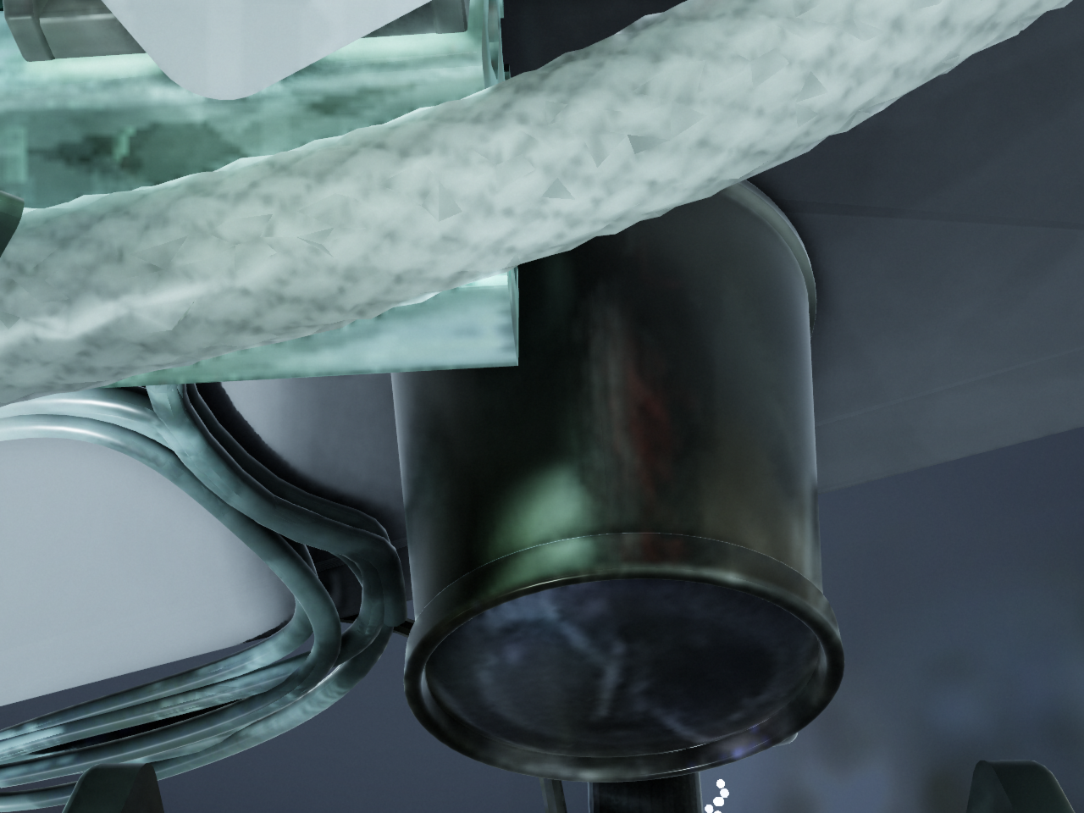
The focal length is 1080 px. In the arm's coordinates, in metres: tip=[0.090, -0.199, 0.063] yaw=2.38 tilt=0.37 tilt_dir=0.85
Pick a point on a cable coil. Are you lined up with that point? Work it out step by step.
Cable coil: pixel (263, 710)
Where the gripper would land: (563, 663)
Offset right in the picture ≈ -0.067 m
Offset up in the picture ≈ -0.115 m
Picture right, in the arm's axes = (cos(yaw), sin(yaw)) = (cos(2.38), sin(2.38)) = (-0.724, 0.690)
Picture up, in the arm's axes = (-sin(yaw), cos(yaw)) = (-0.690, -0.724)
Move = offset right × picture right + offset up × picture up = -0.067 × (-0.724, 0.690) + (-0.115) × (-0.690, -0.724) = (0.128, 0.037) m
Goal = tip + move = (0.090, -0.199) + (0.128, 0.037) = (0.218, -0.162) m
Length of the move = √(0.128² + 0.037²) = 0.133 m
Lined up (within 0.02 m)? 0.133 ≥ 0.02, so no
